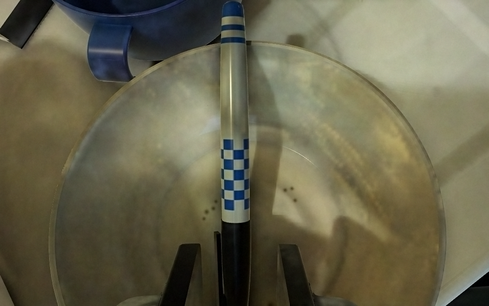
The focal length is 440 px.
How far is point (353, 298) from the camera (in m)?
0.178
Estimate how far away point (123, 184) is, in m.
0.193
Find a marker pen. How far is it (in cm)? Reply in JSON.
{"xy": [240, 190], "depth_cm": 17.3}
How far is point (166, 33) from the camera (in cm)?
20.5
